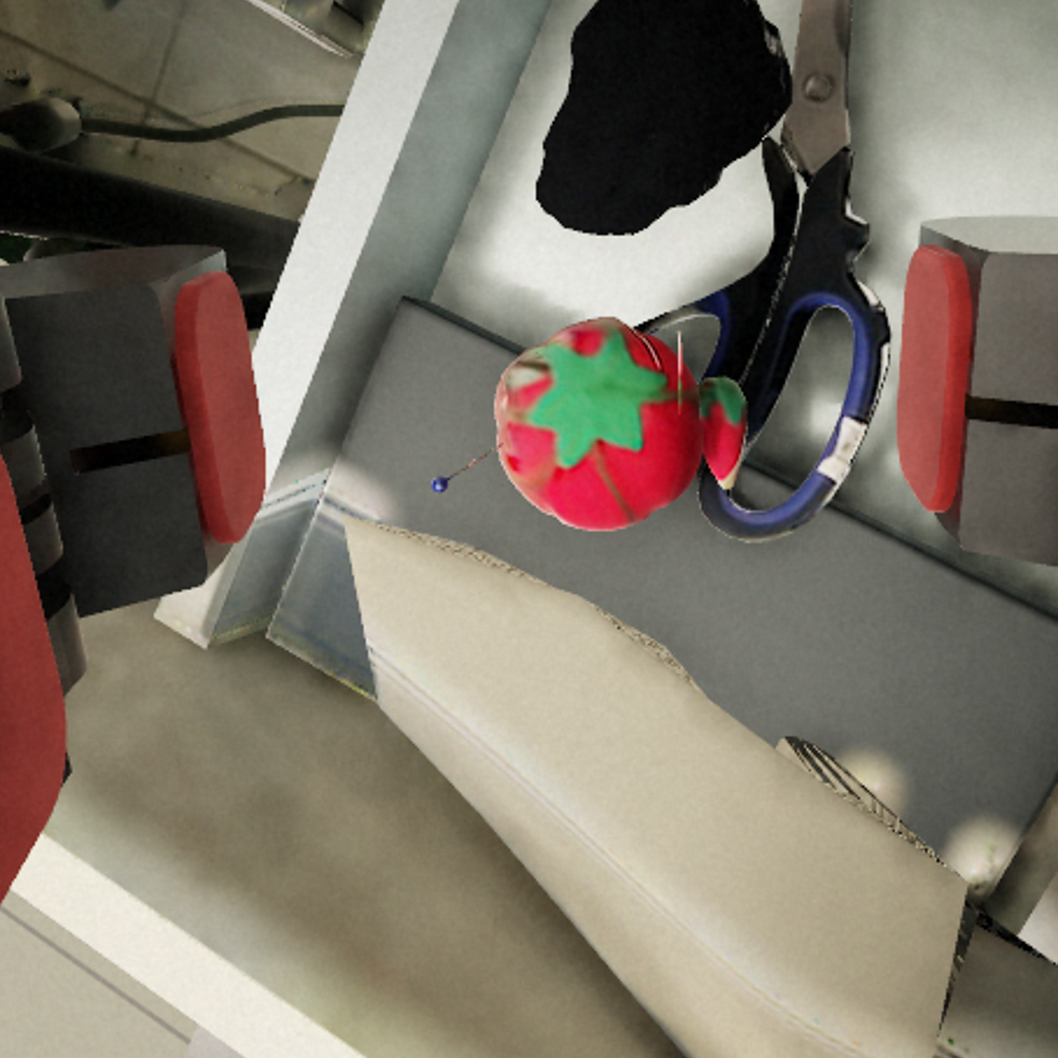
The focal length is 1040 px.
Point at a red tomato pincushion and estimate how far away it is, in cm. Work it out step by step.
Location: (602, 434)
Edge pixels: (496, 395), (741, 459)
Size in the image = √((741 − 496)² + (459 − 395)²) = 253 px
Actual size ≈ 5.8 cm
Depth = focal length × actual size ÷ size in the image = 1040 × 5.8 ÷ 253 = 23.8 cm
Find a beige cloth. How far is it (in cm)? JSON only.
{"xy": [779, 854], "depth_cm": 19.4}
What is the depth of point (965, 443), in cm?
13.0
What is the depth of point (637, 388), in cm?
22.4
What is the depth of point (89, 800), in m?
0.211
